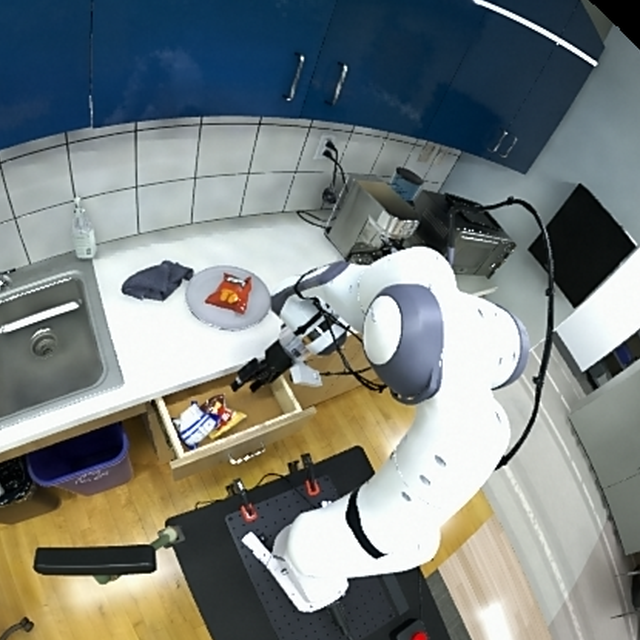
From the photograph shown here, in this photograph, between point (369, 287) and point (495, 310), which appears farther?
point (369, 287)

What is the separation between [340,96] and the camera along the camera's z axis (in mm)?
710

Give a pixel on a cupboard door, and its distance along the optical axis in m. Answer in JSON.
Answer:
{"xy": [472, 91], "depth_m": 0.868}

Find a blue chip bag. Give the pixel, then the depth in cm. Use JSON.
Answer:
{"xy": [196, 418], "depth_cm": 86.0}

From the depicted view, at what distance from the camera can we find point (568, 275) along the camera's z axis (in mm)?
1286

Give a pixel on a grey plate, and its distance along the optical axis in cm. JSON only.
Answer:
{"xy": [227, 321], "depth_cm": 98.8}

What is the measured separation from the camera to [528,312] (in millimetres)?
1637

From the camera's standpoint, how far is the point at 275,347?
814 millimetres

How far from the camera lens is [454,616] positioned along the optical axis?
135.5 centimetres

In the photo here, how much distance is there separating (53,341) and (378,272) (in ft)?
3.462

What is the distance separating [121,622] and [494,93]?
8.011ft

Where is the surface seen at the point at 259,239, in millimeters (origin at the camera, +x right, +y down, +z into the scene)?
(-217, -306, 1283)

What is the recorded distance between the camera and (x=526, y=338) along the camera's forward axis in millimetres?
368

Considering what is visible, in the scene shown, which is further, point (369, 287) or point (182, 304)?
point (182, 304)

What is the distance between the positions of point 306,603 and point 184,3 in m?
1.209

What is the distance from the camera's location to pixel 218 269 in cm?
110.2

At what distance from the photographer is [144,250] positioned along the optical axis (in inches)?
42.15

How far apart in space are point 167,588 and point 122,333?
1.126 meters

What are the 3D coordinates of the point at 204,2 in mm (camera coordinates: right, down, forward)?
(-152, -552, 401)

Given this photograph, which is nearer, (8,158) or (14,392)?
(8,158)
